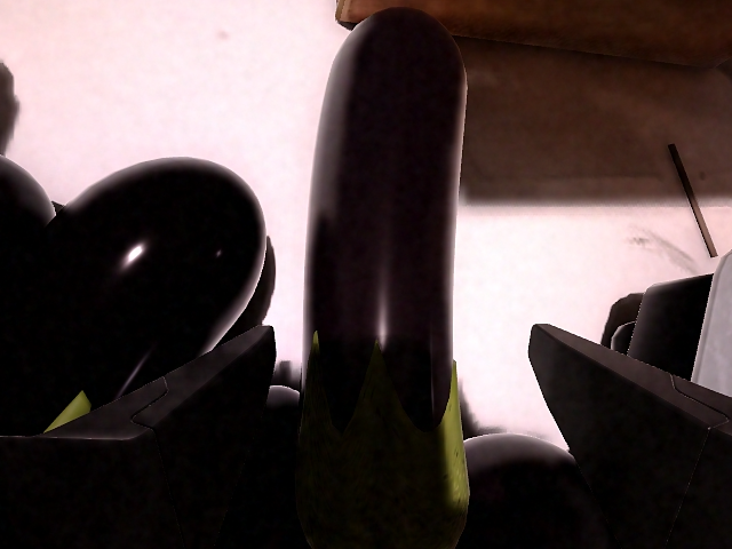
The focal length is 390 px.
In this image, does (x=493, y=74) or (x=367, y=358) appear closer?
(x=367, y=358)

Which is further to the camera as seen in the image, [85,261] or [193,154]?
[193,154]

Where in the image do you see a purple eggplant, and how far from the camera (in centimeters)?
(392, 222), 12.0 centimeters

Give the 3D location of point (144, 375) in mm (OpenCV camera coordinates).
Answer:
(-61, 28, 108)

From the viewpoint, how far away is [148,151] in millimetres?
168

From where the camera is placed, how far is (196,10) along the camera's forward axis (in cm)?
18.7

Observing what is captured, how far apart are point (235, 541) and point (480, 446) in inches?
3.45

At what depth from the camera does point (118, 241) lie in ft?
0.337

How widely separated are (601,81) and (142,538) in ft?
1.046

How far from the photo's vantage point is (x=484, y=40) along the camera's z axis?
23.4 centimetres

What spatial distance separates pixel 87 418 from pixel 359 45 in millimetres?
146

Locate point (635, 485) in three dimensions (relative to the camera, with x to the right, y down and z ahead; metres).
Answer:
(0.049, 0.038, 0.070)

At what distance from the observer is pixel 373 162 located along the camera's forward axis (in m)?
0.127

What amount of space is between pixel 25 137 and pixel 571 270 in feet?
0.870

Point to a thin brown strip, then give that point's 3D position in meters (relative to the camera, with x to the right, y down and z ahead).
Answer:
(685, 184), at (0.210, -0.059, 0.255)

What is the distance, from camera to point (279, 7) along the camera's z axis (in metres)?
0.200

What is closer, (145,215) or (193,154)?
(145,215)

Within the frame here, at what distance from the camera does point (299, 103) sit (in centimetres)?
19.2

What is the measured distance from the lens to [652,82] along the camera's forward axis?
0.884ft
